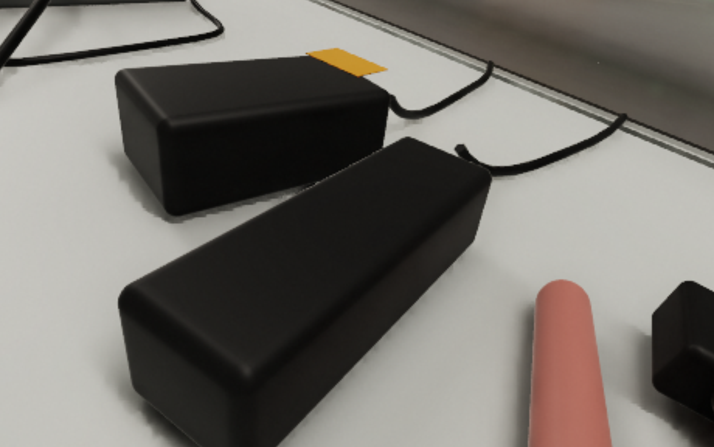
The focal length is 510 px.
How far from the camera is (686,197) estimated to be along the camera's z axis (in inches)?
8.76

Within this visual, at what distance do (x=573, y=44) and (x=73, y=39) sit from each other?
0.38 meters

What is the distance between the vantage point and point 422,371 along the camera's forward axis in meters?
0.13

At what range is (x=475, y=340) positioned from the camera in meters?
0.14

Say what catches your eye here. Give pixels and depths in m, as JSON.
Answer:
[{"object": "pink rod", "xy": [568, 407], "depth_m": 0.103}, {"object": "adapter", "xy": [253, 334], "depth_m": 0.092}]

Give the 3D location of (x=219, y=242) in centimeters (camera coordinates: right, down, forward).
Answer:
(-2.9, 0.4, 11.2)

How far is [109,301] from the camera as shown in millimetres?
137

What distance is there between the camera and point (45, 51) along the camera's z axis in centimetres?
27.0

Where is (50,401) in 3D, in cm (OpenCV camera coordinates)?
(-6.2, 3.6, 11.3)

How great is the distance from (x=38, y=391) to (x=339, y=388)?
63 millimetres

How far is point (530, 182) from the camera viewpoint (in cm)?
21.7

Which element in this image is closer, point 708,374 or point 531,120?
point 708,374

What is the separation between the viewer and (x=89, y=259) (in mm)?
149

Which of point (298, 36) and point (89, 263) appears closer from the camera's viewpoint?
point (89, 263)

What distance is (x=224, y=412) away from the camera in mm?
90

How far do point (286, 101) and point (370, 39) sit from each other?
227mm

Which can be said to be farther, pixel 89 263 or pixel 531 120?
pixel 531 120
